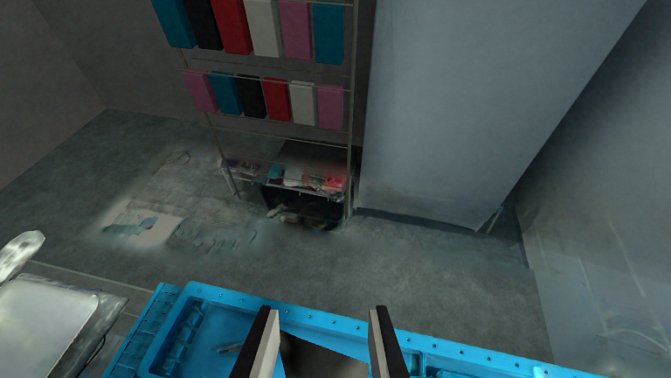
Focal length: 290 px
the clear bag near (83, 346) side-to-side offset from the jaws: left 14 centimeters
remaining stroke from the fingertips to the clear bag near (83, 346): 4 centimeters
